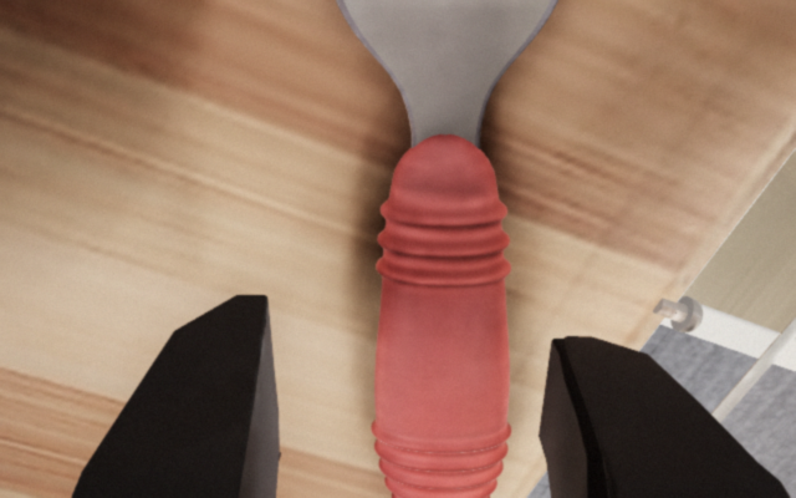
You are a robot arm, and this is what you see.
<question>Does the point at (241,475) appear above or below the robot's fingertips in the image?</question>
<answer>Below.</answer>
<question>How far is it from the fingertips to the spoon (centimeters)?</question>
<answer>4.5 centimeters.</answer>
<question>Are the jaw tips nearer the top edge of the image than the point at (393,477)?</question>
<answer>Yes.</answer>
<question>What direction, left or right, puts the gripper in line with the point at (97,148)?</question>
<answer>Left.</answer>
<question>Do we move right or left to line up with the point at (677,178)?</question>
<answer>Right.</answer>
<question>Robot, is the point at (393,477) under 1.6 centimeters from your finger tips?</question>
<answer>No.</answer>
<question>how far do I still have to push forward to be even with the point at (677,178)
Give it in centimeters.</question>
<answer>2.3 centimeters.</answer>
